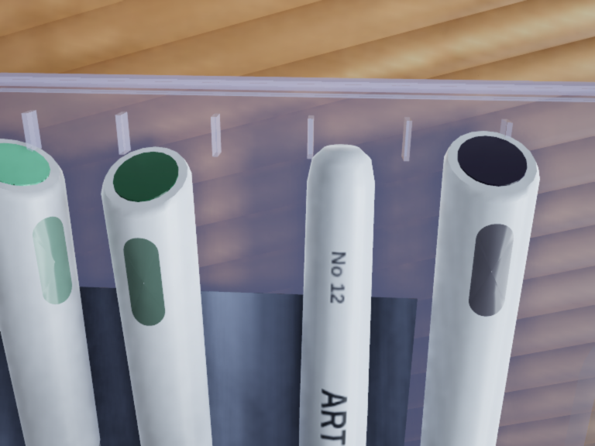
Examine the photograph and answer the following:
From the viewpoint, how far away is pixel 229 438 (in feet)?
0.355

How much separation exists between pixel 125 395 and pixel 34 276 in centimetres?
3.3

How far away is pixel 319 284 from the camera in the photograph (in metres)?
0.084

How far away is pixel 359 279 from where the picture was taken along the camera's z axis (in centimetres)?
8.4

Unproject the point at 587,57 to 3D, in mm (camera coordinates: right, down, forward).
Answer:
(42, -24, 83)

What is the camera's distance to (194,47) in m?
0.086

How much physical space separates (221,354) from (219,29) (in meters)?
0.054

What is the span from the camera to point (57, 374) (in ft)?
0.300

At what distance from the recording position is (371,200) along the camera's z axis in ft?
0.269

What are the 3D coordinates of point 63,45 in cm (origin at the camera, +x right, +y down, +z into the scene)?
(-3.5, -2.7, 8.7)

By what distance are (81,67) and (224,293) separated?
0.139ft

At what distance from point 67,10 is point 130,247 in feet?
0.121

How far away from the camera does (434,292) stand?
8.7 centimetres

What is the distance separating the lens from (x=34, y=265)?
0.277 ft

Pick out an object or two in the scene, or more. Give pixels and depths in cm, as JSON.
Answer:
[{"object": "marker", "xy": [346, 372], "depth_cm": 8.8}]
